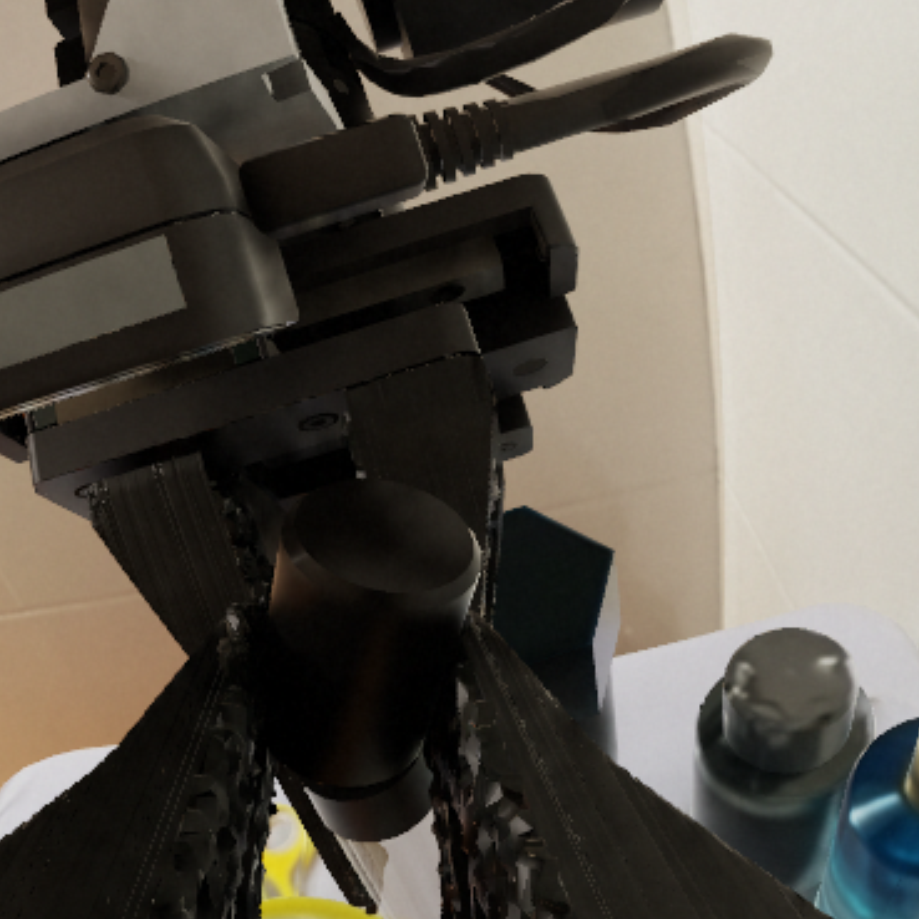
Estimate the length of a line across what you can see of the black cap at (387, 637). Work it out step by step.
True size ≈ 1.7 cm
Endpoints: (269, 614), (452, 651)
Size in pixels = √((452 − 269)² + (651 − 614)²) = 187 px
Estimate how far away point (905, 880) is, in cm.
21.1
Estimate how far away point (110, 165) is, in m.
0.084
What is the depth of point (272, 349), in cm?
15.0
